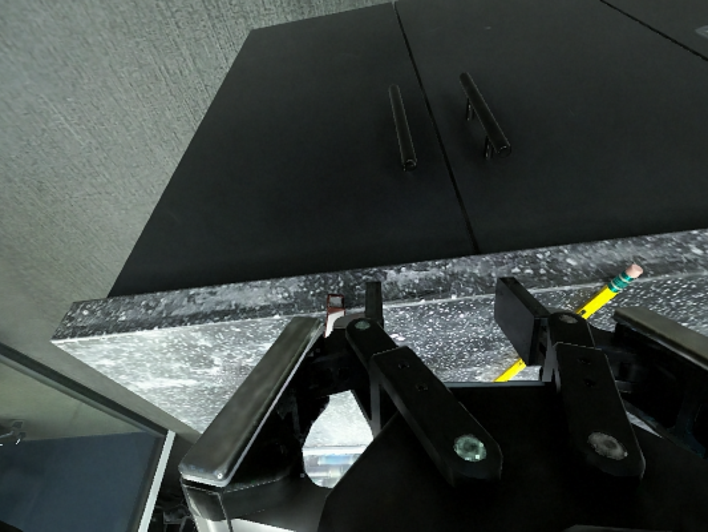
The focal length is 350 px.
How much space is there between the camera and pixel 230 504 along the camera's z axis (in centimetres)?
6.8

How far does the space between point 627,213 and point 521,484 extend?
0.929ft

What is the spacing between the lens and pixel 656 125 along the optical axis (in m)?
0.333

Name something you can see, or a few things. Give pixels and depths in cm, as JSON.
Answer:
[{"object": "yellow pencil", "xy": [587, 311], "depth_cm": 23.0}]

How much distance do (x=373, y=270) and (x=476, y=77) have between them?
348 mm

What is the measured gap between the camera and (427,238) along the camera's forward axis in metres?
0.286

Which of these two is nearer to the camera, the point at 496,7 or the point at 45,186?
the point at 496,7

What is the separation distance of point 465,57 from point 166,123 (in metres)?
0.890

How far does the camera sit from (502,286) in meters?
0.152

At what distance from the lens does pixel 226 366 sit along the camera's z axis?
11.69 inches

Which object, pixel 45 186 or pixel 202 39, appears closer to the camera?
pixel 202 39

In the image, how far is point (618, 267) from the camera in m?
0.224

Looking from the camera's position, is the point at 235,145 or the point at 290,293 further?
the point at 235,145

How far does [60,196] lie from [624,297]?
5.149ft

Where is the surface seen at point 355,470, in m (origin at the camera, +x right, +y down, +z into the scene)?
(0.000, 0.042, 0.072)

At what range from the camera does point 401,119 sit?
0.347 m

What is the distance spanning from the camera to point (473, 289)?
23.1cm

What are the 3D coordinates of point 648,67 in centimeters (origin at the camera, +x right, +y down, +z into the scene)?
(34.0, -22.9, 40.4)
